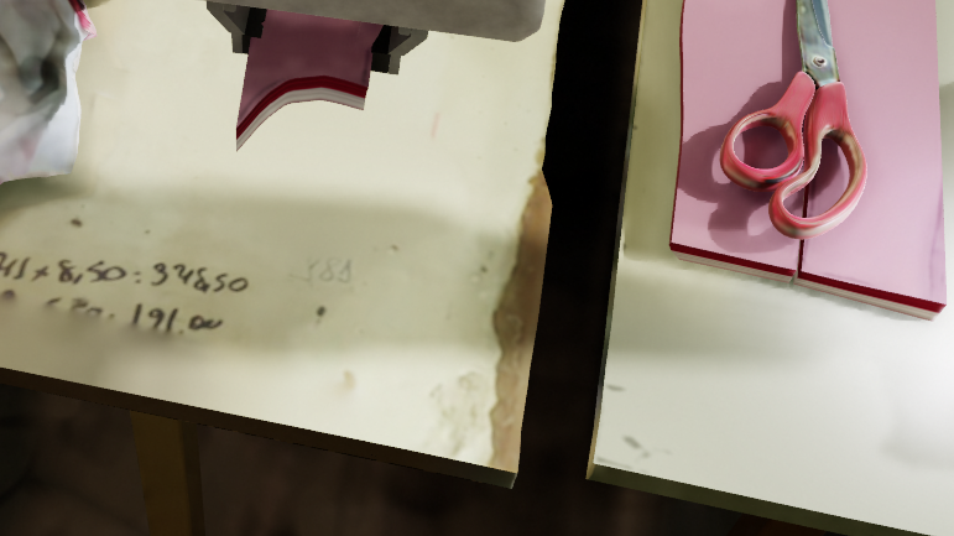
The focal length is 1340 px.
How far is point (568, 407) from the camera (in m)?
1.728
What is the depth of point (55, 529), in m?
1.610
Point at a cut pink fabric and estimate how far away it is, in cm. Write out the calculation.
Pixel: (308, 60)
Edges: (243, 78), (366, 96)
Size in pixels = √((366 - 243)² + (96 - 78)²) = 124 px
Real size ≈ 5.9 cm
Distance from the camera = focal length × real size / size in pixels = 1340 × 5.9 / 124 = 63.8 cm
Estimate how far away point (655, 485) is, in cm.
68.6
